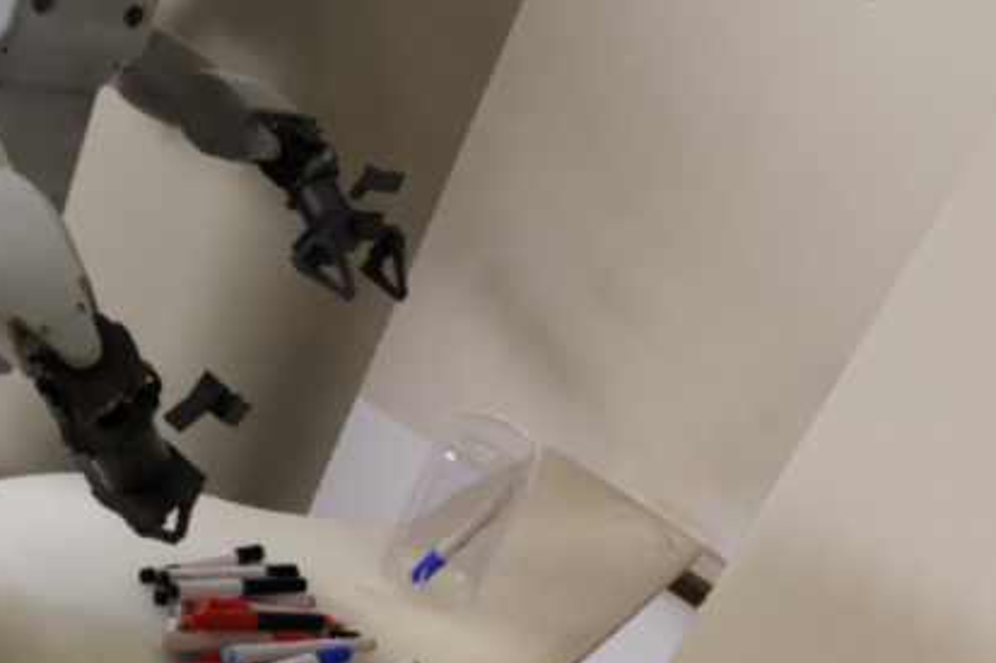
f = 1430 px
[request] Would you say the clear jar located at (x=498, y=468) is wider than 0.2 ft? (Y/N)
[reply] Y
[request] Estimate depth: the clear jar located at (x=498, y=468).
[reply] 4.2 ft
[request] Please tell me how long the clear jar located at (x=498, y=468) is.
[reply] 0.6 ft
